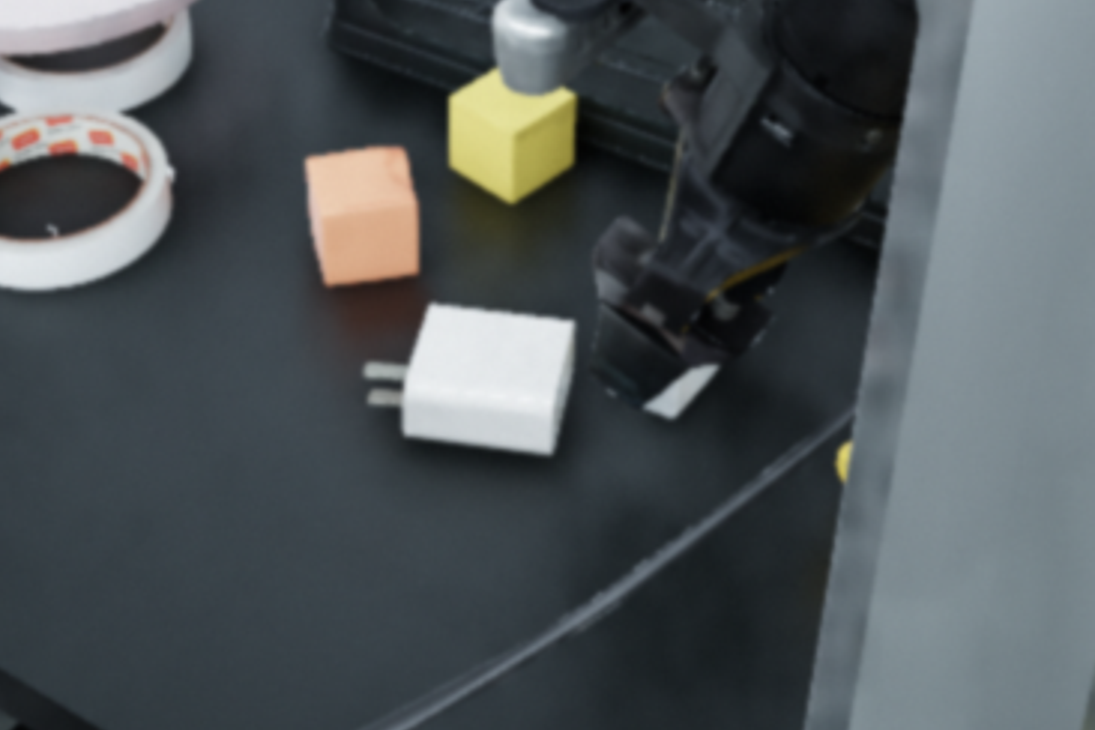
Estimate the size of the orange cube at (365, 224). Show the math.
Real size ≈ 4.9 cm
Edge pixels: (356, 150), (372, 280)
Size in pixels = √((372 - 356)² + (280 - 150)²) = 131 px
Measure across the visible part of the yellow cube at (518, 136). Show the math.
Real size ≈ 4.8 cm
Edge pixels: (449, 133), (574, 139)
Size in pixels = √((574 - 449)² + (139 - 133)²) = 125 px
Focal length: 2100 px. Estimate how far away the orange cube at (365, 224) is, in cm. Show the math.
Distance = focal length × real size / size in pixels = 2100 × 4.9 / 131 = 78.5 cm
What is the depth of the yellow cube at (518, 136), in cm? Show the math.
Distance = focal length × real size / size in pixels = 2100 × 4.8 / 125 = 80.6 cm
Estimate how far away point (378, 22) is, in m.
0.866
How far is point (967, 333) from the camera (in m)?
0.270
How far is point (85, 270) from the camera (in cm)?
78.4
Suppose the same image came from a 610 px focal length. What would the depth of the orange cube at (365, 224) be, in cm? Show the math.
Distance = focal length × real size / size in pixels = 610 × 4.9 / 131 = 22.8 cm
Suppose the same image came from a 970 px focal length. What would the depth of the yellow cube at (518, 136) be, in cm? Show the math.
Distance = focal length × real size / size in pixels = 970 × 4.8 / 125 = 37.2 cm
